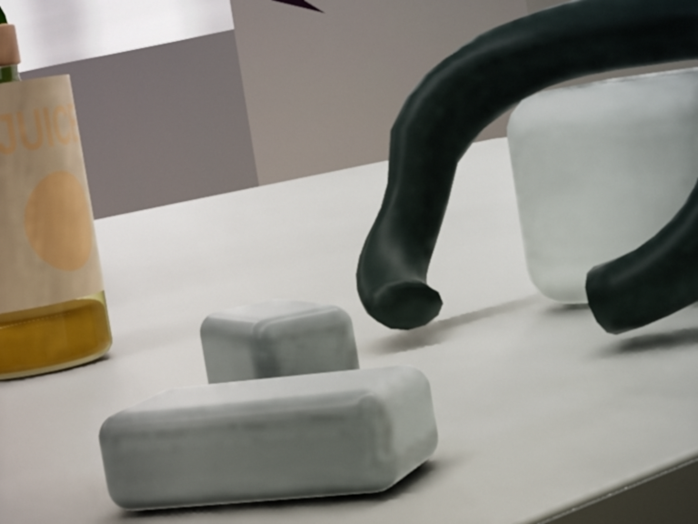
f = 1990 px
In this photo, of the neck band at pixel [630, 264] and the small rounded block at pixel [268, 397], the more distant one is the neck band.
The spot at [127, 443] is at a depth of 19 inches.
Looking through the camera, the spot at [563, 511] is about 17 inches away.
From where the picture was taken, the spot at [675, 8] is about 26 inches away.
